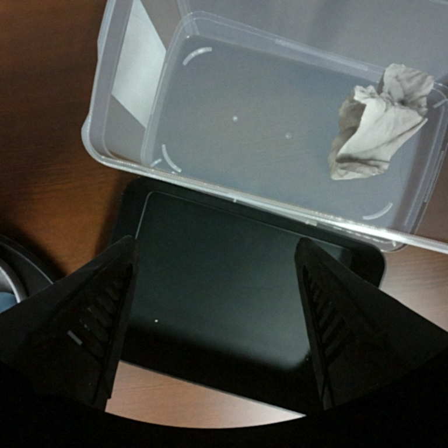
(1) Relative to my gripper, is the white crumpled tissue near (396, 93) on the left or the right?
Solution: Right.
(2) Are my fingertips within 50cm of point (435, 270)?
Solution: Yep.
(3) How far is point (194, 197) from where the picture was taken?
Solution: 24.0cm.
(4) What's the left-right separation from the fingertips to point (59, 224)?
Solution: 19.1cm to the left.
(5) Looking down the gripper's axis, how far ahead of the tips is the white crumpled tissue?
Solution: 16.2cm.
